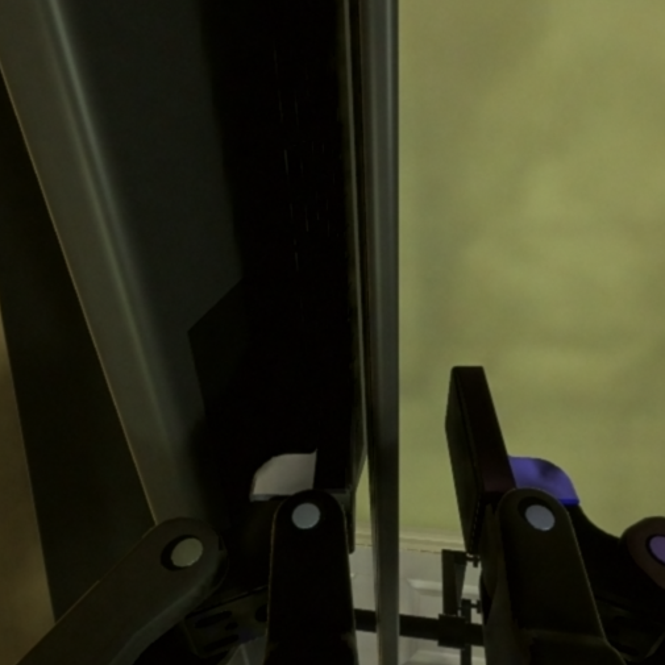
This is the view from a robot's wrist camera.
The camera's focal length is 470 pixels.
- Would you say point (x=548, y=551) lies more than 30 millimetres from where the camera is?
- Yes.
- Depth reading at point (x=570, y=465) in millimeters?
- 1381 millimetres.
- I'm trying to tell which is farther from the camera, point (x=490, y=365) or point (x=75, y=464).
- Point (x=490, y=365).
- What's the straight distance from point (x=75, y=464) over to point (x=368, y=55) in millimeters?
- 184 millimetres.
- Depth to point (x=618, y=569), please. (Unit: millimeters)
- 72 millimetres.
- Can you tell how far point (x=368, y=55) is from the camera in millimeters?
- 67 millimetres.
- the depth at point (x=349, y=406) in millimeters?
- 103 millimetres.
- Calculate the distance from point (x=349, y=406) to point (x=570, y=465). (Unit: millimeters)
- 1523 millimetres.
